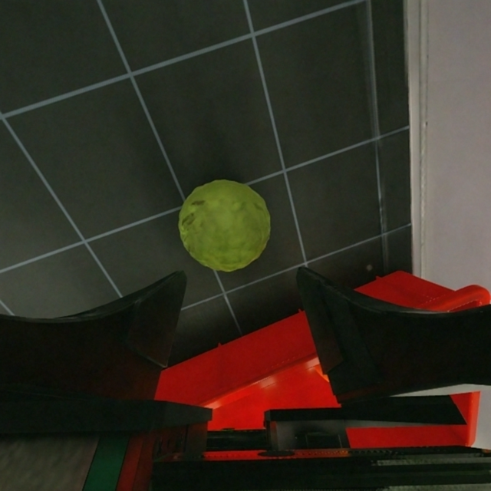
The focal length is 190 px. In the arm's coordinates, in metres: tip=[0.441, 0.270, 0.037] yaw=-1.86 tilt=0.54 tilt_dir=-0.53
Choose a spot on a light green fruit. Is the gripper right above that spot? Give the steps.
Light green fruit: at (233, 212)
Where the gripper would land: (240, 263)
Gap right in the picture ≈ -0.004 m
Gap up in the picture ≈ 0.041 m
Picture right, in the arm's axes = (cos(yaw), sin(yaw)) = (cos(-1.86), sin(-1.86)) = (-0.285, -0.958)
Picture up, in the arm's axes = (-sin(yaw), cos(yaw)) = (0.958, -0.285)
Move = gap right × picture right + gap up × picture up = -0.004 × (-0.285, -0.958) + 0.041 × (0.958, -0.285) = (0.040, -0.008) m
Target = tip + move = (0.441, 0.270) + (0.040, -0.008) = (0.481, 0.262) m
Distance to move = √(0.040² + (-0.008)²) = 0.041 m
Lined up (within 0.02 m)? 0.041 ≥ 0.02, so no
